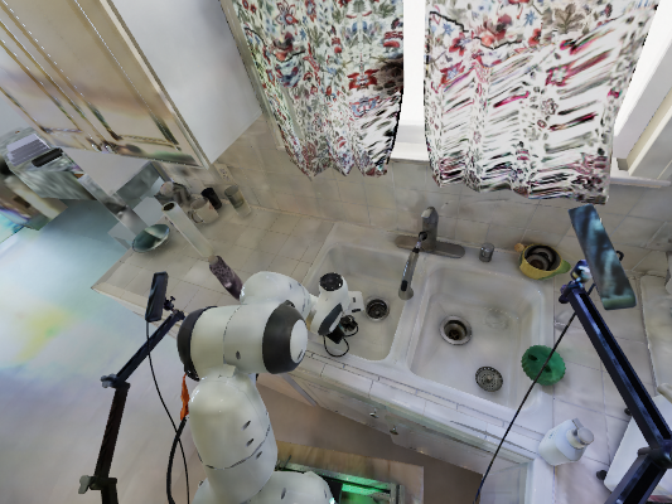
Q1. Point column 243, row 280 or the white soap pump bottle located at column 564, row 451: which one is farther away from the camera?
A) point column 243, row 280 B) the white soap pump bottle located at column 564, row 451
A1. A)

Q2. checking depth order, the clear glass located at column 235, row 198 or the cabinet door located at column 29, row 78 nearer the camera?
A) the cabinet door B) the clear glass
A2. A)

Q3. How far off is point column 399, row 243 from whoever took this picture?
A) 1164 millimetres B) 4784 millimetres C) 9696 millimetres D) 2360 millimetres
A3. A)

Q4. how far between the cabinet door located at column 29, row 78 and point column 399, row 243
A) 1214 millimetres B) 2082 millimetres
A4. A)

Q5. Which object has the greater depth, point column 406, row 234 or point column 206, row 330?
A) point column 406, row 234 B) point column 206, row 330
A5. A)

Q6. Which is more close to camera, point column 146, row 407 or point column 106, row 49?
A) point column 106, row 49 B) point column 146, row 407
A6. A)

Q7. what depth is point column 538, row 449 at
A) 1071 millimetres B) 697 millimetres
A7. B)

